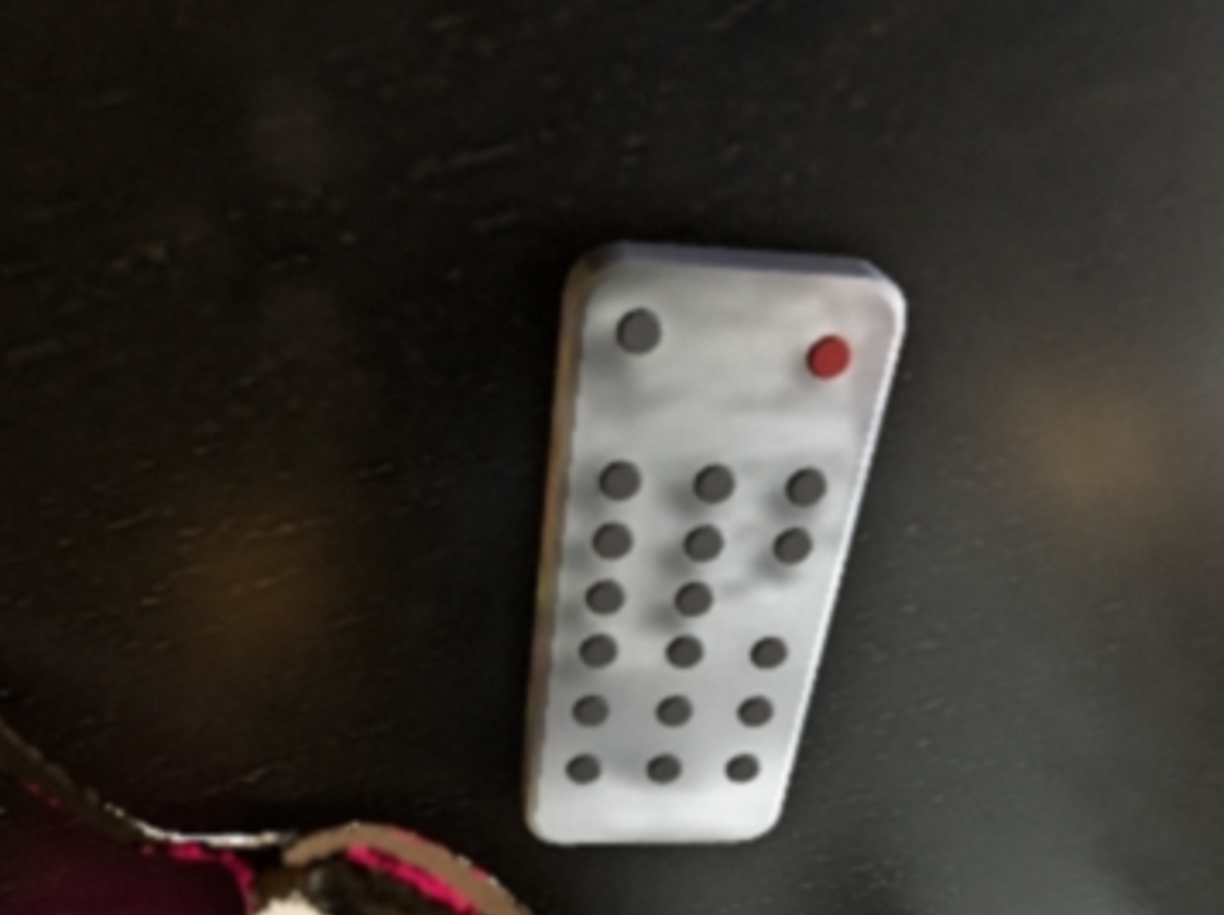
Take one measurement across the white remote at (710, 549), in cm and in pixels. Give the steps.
Real span ≈ 4.4 cm
Edges: (541, 535), (843, 561)
Span in pixels = √((843 - 541)² + (561 - 535)²) = 303 px
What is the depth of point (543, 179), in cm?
12.4
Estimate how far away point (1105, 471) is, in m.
0.154
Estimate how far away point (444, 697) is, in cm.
16.2
